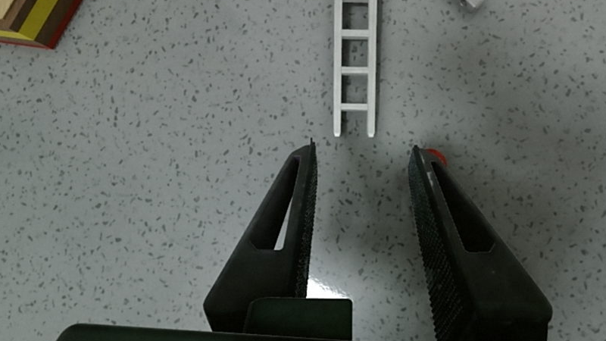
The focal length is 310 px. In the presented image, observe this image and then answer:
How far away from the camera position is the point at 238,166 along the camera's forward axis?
18.5 centimetres

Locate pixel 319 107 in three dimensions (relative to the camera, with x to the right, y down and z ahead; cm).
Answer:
(1.2, -3.4, 17.7)

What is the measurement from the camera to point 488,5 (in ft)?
0.529

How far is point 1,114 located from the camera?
0.736ft

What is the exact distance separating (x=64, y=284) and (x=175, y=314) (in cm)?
7.0

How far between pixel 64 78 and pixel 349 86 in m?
0.173

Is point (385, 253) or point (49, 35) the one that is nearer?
point (385, 253)

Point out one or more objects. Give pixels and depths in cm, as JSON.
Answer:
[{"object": "ladder", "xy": [370, 126], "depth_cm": 16.2}]

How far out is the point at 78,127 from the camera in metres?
0.211

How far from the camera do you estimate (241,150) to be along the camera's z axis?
185 mm

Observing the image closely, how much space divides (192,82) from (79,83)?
0.233ft

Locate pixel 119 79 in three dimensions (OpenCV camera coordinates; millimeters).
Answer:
(-104, -52, 208)

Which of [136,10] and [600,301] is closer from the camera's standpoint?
[600,301]

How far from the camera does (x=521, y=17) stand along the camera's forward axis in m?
0.156

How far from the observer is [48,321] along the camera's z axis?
20.2 centimetres

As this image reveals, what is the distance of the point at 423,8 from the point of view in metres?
0.169

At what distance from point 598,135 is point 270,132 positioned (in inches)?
6.87

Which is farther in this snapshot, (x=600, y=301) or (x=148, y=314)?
(x=148, y=314)
